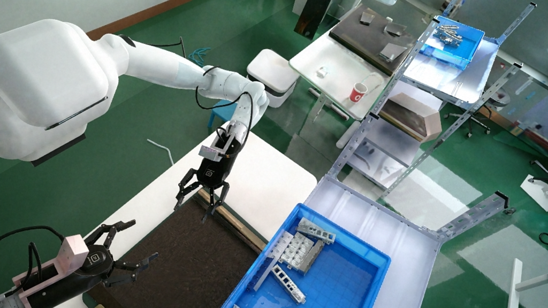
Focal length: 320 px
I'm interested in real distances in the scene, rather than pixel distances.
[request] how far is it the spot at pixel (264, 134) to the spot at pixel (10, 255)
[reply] 1.76m
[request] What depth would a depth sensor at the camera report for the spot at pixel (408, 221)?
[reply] 1.18m
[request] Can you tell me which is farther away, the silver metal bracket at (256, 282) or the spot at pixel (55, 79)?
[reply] The silver metal bracket at (256, 282)
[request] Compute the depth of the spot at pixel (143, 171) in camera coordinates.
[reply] 2.17m
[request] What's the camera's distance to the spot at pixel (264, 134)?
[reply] 2.62m
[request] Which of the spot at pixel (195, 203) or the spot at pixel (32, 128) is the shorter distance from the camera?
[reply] The spot at pixel (32, 128)
